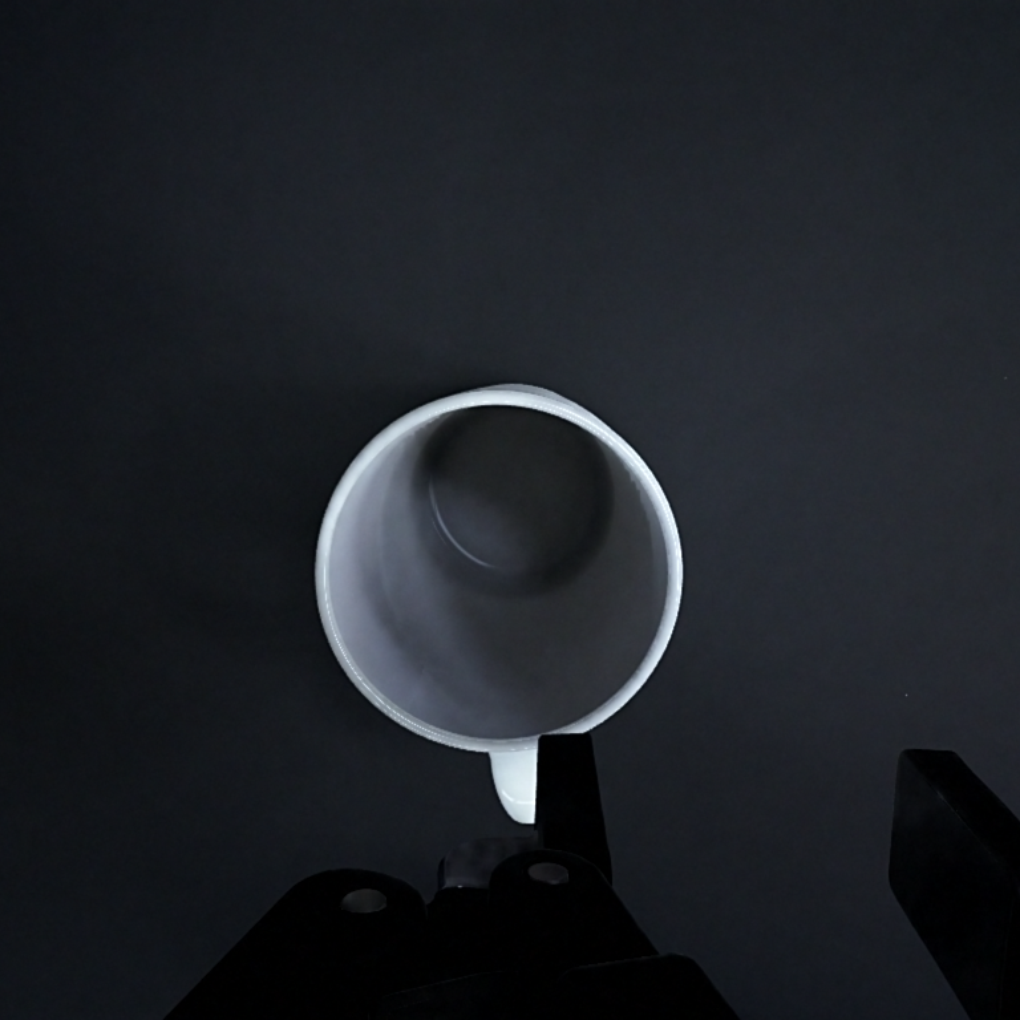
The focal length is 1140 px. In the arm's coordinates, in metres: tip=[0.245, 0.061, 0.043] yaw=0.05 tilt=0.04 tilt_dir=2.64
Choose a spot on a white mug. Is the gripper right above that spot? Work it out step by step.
White mug: at (565, 575)
Where the gripper would land: (667, 619)
Offset right in the picture ≈ -0.020 m
Offset up in the picture ≈ -0.018 m (as if seen from straight overhead; perspective puts the point's pixel above the landing spot)
Picture right, in the arm's axes = (cos(yaw), sin(yaw)) = (cos(0.05), sin(0.05)) = (0.999, 0.050)
Picture up, in the arm's axes = (-sin(yaw), cos(yaw)) = (-0.050, 0.999)
Move = offset right × picture right + offset up × picture up = -0.020 × (0.999, 0.050) + (-0.018) × (-0.050, 0.999) = (-0.019, -0.019) m
Target = tip + move = (0.245, 0.061) + (-0.019, -0.019) = (0.226, 0.042) m
Distance to move = √((-0.019)² + (-0.019)²) = 0.027 m
Lined up (within 0.02 m)? 0.027 ≥ 0.02, so no
